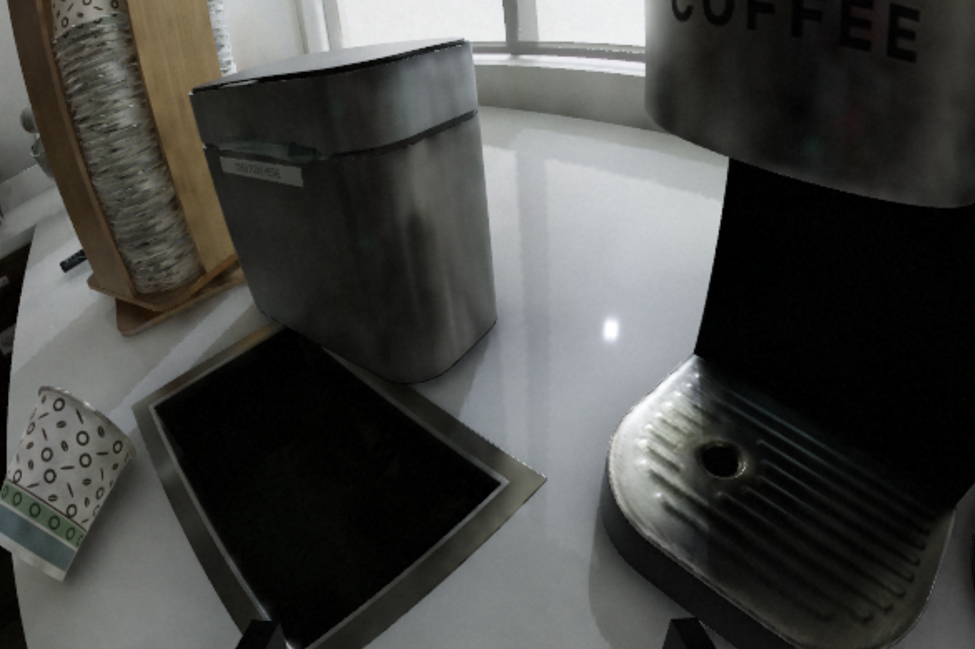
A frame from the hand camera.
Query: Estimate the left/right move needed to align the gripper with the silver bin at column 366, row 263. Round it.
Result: Left by 0.06 meters.
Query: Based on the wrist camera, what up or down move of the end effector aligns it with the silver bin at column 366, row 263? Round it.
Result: Up by 0.08 meters.
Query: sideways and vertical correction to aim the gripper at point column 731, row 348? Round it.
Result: Right by 0.16 meters and up by 0.04 meters.
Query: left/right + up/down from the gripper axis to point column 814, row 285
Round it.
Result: Right by 0.17 meters and up by 0.08 meters.
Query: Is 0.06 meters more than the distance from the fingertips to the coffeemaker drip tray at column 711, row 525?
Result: No.
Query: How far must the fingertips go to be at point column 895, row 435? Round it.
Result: 0.24 meters.
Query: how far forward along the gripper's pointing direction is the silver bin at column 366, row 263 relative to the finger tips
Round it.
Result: 0.20 meters.
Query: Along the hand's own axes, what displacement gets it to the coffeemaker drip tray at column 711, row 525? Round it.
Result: Right by 0.11 meters, down by 0.03 meters and forward by 0.08 meters.
